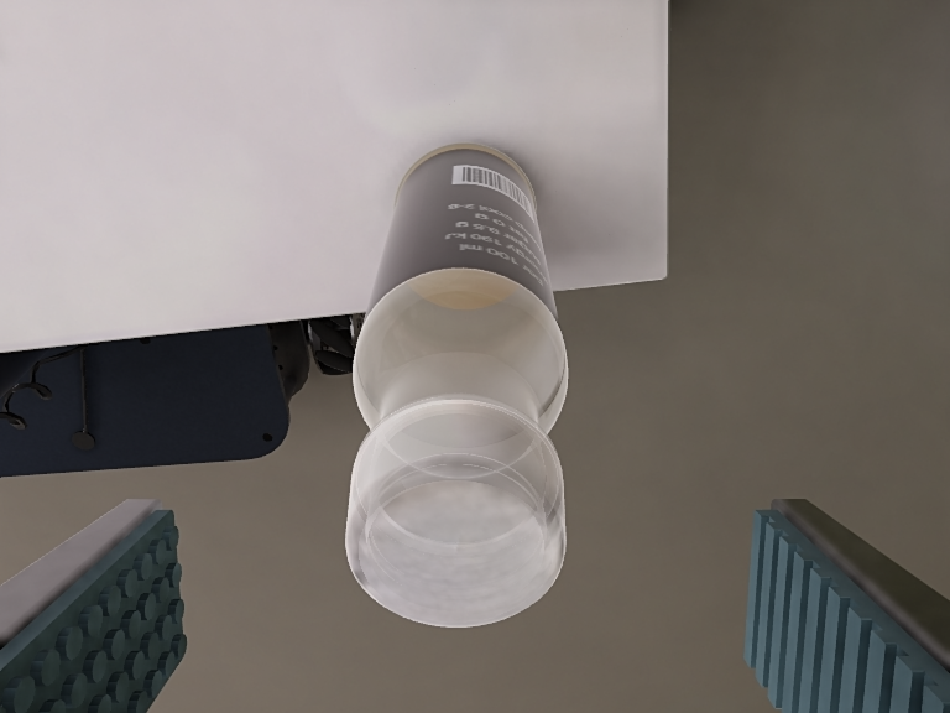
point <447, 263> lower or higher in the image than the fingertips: Higher.
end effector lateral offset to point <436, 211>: 1 centimeter left.
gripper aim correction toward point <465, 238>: 0 centimeters left, 4 centimeters up.
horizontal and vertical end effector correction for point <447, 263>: 1 centimeter left, 4 centimeters up.
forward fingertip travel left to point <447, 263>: 8 centimeters.
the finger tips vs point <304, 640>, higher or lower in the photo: Higher.
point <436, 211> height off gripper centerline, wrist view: 5 centimeters up.
